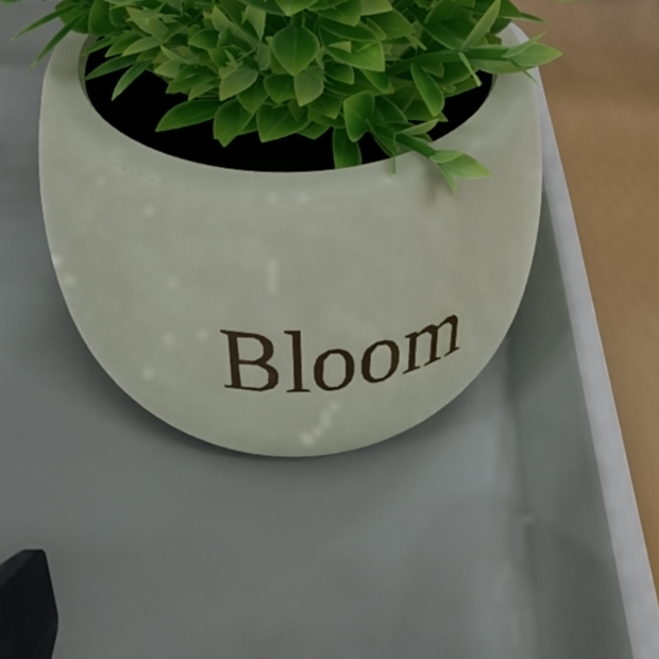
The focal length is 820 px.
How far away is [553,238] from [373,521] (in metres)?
0.094

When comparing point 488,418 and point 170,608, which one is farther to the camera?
point 488,418

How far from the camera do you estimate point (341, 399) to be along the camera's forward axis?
0.169 meters

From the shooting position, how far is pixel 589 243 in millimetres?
259

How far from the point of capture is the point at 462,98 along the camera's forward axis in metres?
0.182

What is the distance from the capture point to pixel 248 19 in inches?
5.81

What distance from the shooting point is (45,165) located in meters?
0.169

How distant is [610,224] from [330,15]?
16.7 centimetres

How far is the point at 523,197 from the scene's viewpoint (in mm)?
169

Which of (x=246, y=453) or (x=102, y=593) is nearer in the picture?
(x=102, y=593)

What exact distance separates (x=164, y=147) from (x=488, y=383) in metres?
0.103

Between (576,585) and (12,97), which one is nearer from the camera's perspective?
(576,585)

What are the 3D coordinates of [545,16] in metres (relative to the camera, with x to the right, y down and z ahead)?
(0.096, -0.139, 0.363)

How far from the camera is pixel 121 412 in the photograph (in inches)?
8.20

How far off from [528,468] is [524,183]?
0.221ft

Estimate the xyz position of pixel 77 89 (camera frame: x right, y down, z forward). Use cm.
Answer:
(-5.0, -4.8, 16.3)

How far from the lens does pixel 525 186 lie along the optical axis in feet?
0.553

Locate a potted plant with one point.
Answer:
(186, 192)
